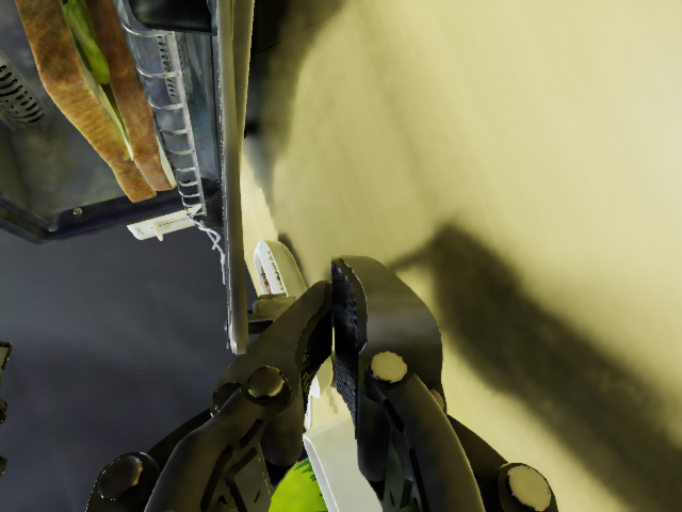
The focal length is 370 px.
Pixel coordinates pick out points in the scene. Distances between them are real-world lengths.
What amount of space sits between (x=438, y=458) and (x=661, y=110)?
0.068m

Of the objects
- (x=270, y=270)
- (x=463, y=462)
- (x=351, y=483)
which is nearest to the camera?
(x=463, y=462)

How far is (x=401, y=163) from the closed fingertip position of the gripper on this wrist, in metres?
0.050

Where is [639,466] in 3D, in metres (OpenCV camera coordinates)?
(0.068, 0.048, 0.084)

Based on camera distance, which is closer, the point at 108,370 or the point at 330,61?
the point at 330,61

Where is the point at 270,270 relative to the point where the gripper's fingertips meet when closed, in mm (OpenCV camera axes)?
(-72, 5, 255)

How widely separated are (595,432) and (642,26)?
8.9cm

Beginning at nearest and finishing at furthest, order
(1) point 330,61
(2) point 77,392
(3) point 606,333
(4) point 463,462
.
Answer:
(4) point 463,462 < (3) point 606,333 < (1) point 330,61 < (2) point 77,392

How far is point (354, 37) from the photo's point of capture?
0.444 ft

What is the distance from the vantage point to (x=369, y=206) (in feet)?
0.550

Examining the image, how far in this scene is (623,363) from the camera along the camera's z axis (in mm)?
80

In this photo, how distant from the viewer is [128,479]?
0.071 metres

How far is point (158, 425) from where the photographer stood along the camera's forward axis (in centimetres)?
86.0

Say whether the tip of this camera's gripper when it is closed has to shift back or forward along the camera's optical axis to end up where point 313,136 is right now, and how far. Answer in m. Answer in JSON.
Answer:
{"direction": "forward", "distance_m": 0.069}

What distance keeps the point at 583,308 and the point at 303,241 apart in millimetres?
226

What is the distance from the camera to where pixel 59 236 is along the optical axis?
0.312 metres

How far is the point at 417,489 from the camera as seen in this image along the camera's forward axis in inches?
2.42

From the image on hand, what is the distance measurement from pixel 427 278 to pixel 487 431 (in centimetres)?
6.0

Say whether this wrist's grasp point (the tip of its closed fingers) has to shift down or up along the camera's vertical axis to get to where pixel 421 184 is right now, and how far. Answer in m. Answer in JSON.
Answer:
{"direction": "up", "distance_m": 0.035}

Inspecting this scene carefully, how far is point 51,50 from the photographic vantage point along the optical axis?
148 mm

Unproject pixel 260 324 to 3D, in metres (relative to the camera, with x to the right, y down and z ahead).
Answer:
(-0.038, 0.033, 0.176)

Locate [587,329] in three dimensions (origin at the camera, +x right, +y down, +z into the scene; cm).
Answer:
(5.7, 1.7, 8.6)

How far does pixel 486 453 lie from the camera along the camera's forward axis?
0.082 metres

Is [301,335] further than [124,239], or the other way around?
[124,239]

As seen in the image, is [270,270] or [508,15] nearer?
[508,15]

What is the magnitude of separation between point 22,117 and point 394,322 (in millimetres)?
390

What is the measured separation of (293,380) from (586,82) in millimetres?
88
